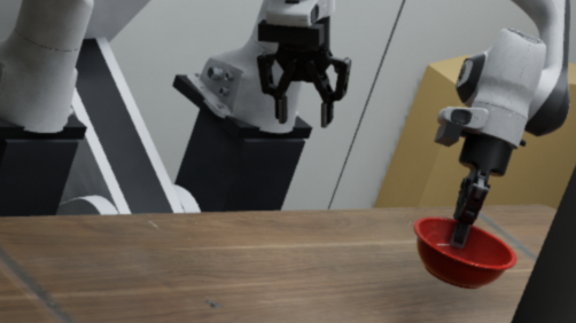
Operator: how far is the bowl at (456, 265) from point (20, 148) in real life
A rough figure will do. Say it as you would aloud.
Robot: seventy-four centimetres
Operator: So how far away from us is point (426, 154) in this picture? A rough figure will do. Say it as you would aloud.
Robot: four hundred seventy-nine centimetres
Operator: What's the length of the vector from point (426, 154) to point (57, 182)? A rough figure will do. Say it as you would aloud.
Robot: one hundred forty-eight centimetres
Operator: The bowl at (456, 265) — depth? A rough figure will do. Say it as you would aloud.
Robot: three hundred thirteen centimetres
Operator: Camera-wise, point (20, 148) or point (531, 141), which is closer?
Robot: point (20, 148)
